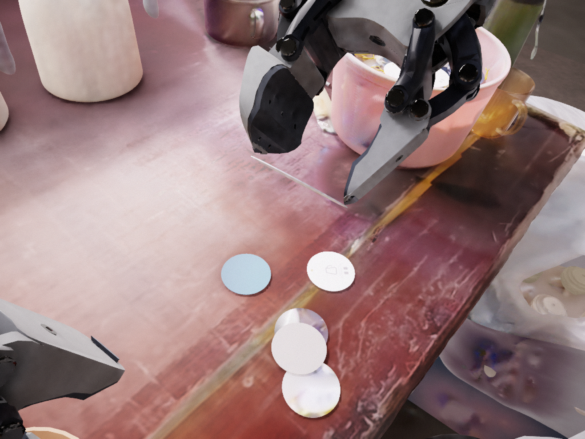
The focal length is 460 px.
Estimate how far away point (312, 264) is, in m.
0.502
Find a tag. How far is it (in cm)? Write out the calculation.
Pixel: (332, 270)
Opposite edges: (306, 271), (354, 271)
Apparent span = 354 − 306 = 48 px
Real span ≈ 5.3 cm
Depth = focal length × real span ÷ apparent span = 460 × 5.3 ÷ 48 = 50.8 cm
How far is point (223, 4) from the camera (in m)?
0.752
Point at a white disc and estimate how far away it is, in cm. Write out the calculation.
Pixel: (319, 389)
Opposite edges: (284, 398), (339, 385)
Apparent span = √((339 − 284)² + (398 − 385)²) = 57 px
Real span ≈ 5.1 cm
Depth = focal length × real span ÷ apparent span = 460 × 5.1 ÷ 57 = 41.2 cm
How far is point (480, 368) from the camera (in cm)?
80.1
